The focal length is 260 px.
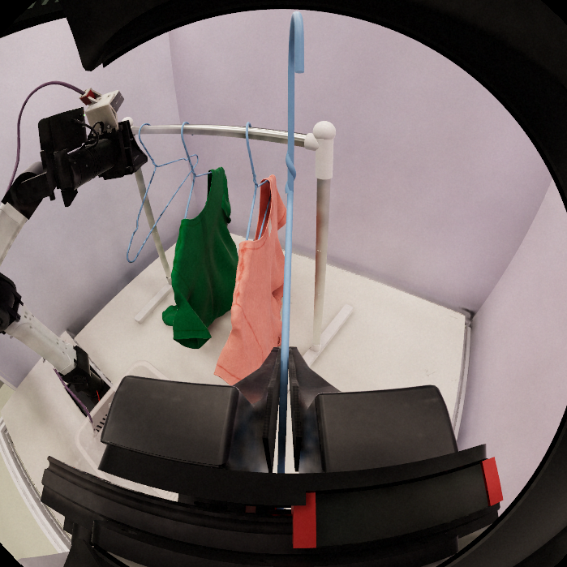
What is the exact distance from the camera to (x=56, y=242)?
0.59 m

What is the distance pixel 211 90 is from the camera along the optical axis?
682mm

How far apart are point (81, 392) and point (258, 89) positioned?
39.41 inches

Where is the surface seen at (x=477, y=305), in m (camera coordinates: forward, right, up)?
(0.711, 0.641, -0.069)

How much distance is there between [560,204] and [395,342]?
22.32 inches

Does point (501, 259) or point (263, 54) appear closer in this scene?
point (263, 54)

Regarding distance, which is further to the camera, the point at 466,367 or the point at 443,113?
the point at 466,367

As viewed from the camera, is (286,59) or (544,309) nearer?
(544,309)

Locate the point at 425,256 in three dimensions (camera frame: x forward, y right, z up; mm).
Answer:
(720, 429, 83)

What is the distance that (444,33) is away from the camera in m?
0.009

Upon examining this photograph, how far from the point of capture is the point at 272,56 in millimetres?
532

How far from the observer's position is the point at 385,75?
451mm

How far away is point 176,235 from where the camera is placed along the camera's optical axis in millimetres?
1055

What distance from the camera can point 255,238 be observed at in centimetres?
51.8

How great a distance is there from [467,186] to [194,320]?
695 millimetres

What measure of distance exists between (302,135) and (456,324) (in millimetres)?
727

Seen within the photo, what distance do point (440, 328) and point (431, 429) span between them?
81.9 centimetres

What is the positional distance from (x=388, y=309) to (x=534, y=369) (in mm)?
474

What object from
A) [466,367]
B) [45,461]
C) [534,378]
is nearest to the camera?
[534,378]

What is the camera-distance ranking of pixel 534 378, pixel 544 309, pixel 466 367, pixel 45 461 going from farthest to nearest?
pixel 466 367, pixel 45 461, pixel 544 309, pixel 534 378

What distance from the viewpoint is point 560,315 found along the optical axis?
0.933ft

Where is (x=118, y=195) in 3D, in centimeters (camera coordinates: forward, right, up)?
(73.9, -55.7, 29.7)

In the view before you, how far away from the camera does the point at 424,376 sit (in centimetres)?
59.6
